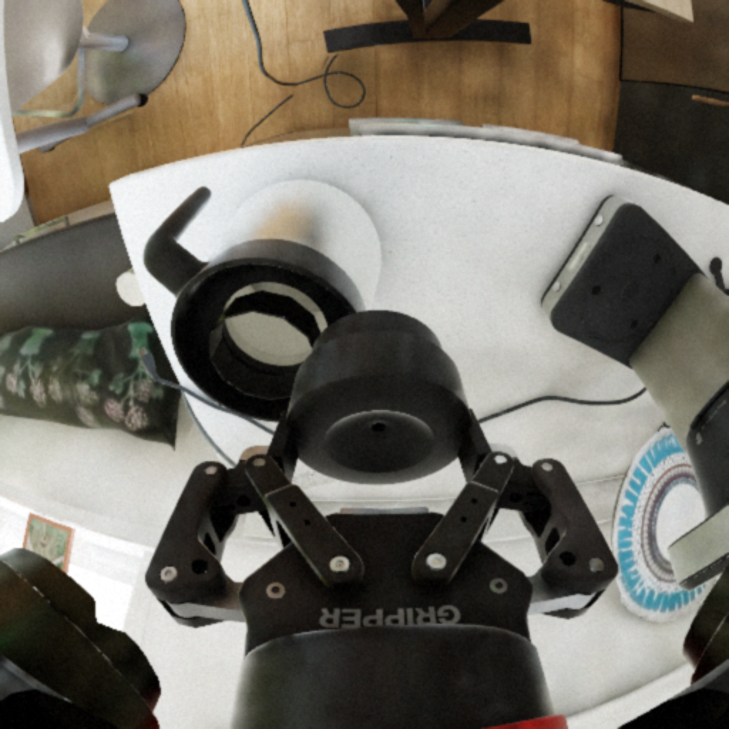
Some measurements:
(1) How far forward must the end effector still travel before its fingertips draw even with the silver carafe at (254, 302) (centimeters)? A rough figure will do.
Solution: 4 cm ahead.
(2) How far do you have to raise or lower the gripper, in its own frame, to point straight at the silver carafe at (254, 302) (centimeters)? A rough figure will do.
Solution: You need 5 cm up.
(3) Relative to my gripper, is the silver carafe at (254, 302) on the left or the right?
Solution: Left, judging by the image.
